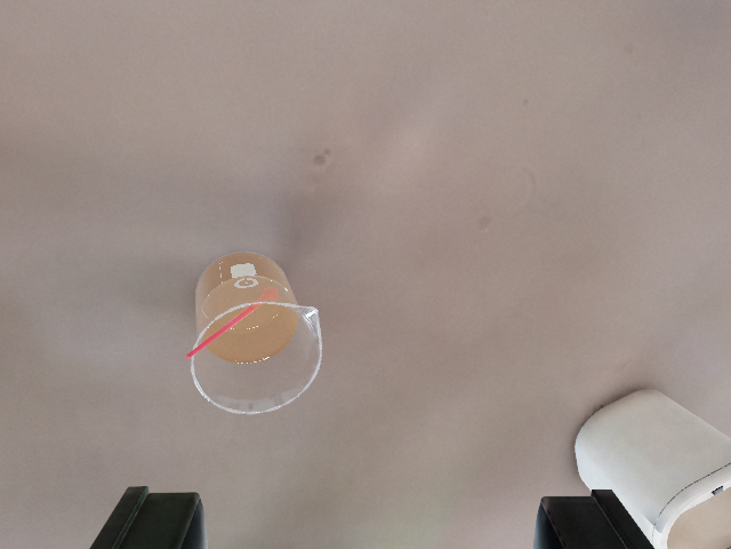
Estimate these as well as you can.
In terms of depth, which comes first from the camera: the spot at (314,235) or the spot at (384,396)?
The spot at (314,235).
What's the straight distance from the spot at (146,502) over to the spot at (139,442)? (in inches)
About 14.3 inches.
Give the depth of the spot at (624,188) relative to the camera. (in inches)
About 18.5 inches.
Which is more close to camera, the spot at (139,442) or the spot at (454,484)?
The spot at (139,442).
what depth is the spot at (146,502) at
(in inches)
About 4.0 inches.
Quick one: depth of the spot at (190,287)? (in inches)
About 15.2 inches.
The spot at (384,396) and the spot at (454,484): distance? (in inches)
About 6.0 inches.
